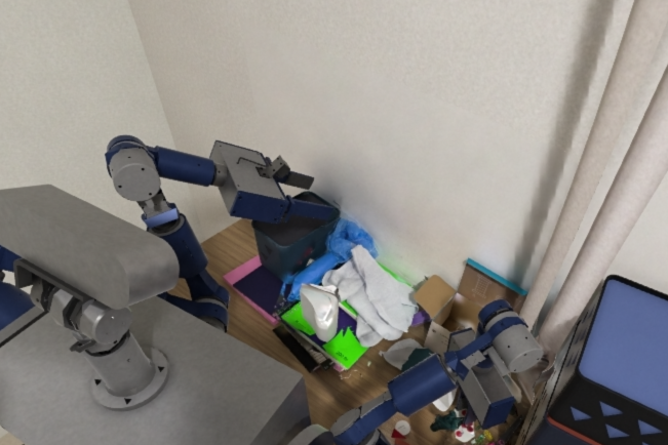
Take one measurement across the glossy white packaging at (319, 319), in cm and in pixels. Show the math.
Physical size ≈ 11.6 cm
Opposite edges: (319, 286), (319, 339)
Apparent size = 339 - 286 = 53 px
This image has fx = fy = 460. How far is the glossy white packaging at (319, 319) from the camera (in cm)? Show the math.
Distance from the camera = focal length * physical size / apparent size = 460 * 11.6 / 53 = 100.7 cm
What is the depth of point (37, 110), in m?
1.193
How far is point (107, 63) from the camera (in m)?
1.266
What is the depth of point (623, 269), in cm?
74.9
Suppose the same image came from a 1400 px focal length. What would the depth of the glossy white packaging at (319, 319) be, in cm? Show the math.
Distance from the camera = focal length * physical size / apparent size = 1400 * 11.6 / 53 = 306.4 cm
